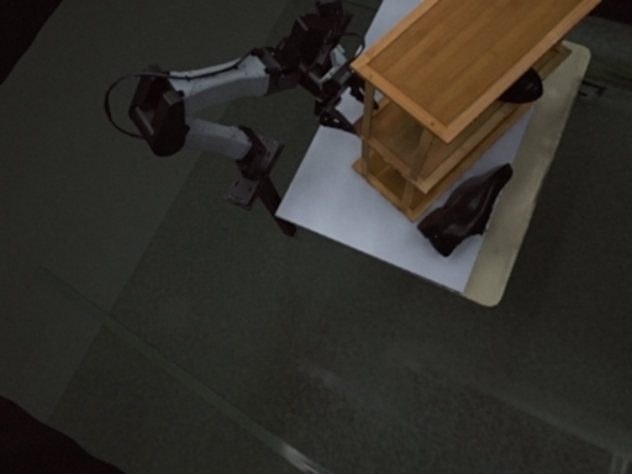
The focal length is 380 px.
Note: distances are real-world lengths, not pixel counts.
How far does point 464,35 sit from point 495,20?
60 mm

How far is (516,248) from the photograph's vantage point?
94.6cm

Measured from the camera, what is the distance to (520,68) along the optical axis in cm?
62.3

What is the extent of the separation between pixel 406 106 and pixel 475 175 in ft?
1.37

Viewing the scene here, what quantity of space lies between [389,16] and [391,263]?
2.445 ft

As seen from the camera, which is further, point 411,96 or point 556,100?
point 556,100

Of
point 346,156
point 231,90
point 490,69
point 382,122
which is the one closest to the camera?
point 490,69

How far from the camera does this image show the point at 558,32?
24.91 inches

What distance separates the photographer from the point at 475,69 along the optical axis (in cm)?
63.5

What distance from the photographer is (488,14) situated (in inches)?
26.07

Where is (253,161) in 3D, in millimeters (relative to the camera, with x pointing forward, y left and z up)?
(906, 149, 182)

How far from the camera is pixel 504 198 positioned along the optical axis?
980 millimetres

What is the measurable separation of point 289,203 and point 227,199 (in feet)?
0.54

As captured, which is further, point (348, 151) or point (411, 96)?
point (348, 151)

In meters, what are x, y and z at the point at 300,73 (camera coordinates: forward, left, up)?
(0.754, 0.031, 0.326)

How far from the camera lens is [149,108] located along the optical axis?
66.5 centimetres

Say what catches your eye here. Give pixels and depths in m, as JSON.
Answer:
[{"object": "black leather shoe", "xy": [446, 230], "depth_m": 0.860}]

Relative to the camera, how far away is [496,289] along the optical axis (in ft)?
3.04
